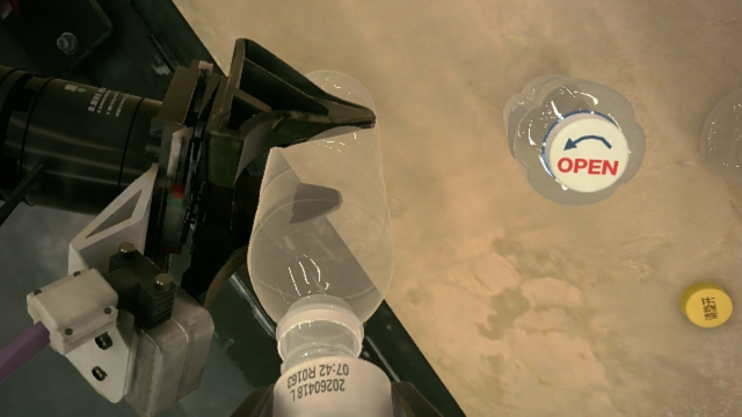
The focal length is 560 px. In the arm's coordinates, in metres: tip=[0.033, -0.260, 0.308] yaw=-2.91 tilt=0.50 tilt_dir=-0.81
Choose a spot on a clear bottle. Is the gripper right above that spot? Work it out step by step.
Clear bottle: pixel (328, 194)
Where the gripper would land: (441, 174)
Offset right in the picture ≈ -0.028 m
Offset up in the picture ≈ 0.027 m, after correcting for the viewing angle (in raw pixels, the point is below the landing spot)
Picture right, in the arm's axes = (cos(yaw), sin(yaw)) = (cos(-2.91), sin(-2.91)) = (-0.973, -0.230)
Picture up, in the arm's axes = (-sin(yaw), cos(yaw)) = (0.230, -0.973)
Move = offset right × picture right + offset up × picture up = -0.028 × (-0.973, -0.230) + 0.027 × (0.230, -0.973) = (0.033, -0.020) m
New position = tip + move = (0.033, -0.260) + (0.033, -0.020) = (0.066, -0.280) m
Length of the move = √(0.033² + (-0.020)²) = 0.039 m
Lined up (within 0.02 m)? 0.039 ≥ 0.02, so no
